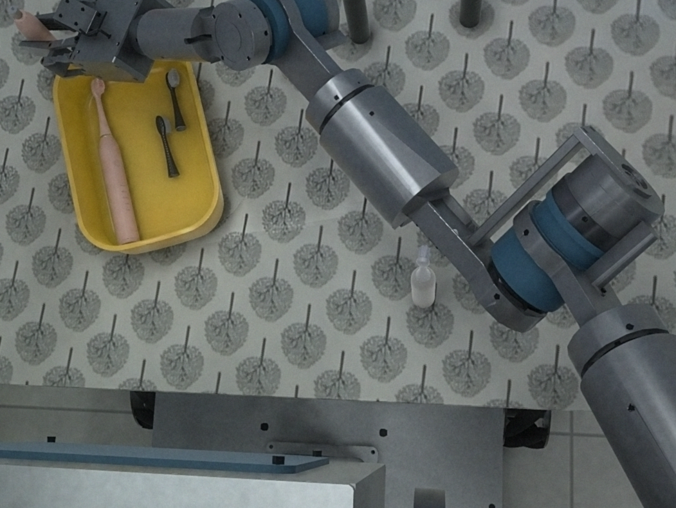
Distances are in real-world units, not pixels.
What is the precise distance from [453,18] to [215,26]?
1.258 ft

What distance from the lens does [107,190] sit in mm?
1015

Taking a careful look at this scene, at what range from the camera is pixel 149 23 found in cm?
79.8

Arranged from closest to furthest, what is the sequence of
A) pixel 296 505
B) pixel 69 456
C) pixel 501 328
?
pixel 296 505
pixel 69 456
pixel 501 328

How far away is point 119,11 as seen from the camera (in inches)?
33.38

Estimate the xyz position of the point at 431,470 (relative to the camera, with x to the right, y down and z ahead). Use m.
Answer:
(0.143, 0.331, 1.355)

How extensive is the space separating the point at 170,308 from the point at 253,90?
27.3cm

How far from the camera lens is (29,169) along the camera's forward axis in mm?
1055

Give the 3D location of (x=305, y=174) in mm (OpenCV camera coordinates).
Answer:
(-37, -92, 1019)

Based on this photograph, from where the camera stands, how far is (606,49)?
1.012 meters

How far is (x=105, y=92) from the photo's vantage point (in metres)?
1.062

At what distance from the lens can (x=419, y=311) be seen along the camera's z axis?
97.4 cm

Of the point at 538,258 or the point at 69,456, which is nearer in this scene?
the point at 69,456

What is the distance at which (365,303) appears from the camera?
3.221 feet

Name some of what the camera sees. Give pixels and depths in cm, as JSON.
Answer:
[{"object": "pale toothbrush", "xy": [422, 293], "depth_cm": 88.0}, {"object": "pink toothbrush", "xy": [26, 25], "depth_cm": 94.8}]

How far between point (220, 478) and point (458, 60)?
0.754 metres

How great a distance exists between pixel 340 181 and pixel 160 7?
28.4 cm

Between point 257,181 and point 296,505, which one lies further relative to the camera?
point 257,181
